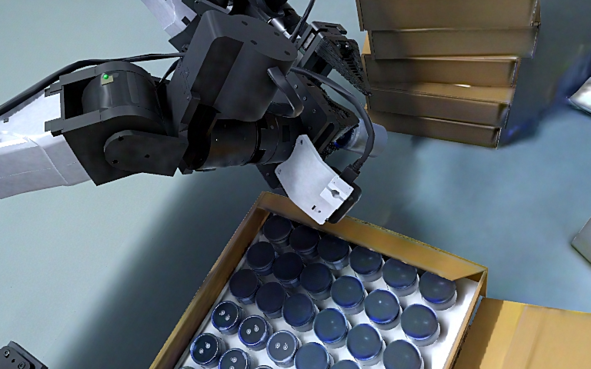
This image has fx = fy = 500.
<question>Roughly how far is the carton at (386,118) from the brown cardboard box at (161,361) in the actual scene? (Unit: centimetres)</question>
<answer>77.0 cm</answer>
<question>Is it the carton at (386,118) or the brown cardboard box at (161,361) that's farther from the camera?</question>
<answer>The carton</answer>
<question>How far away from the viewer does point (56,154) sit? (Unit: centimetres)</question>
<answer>34.4 cm</answer>
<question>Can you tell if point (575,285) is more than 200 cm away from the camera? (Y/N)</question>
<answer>N</answer>
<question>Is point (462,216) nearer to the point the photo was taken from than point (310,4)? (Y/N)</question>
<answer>N</answer>
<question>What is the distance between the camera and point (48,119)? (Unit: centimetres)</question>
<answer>34.4 cm</answer>
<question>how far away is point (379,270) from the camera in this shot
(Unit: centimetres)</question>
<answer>59.7 cm</answer>
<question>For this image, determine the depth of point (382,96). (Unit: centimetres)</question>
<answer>109.0 cm</answer>
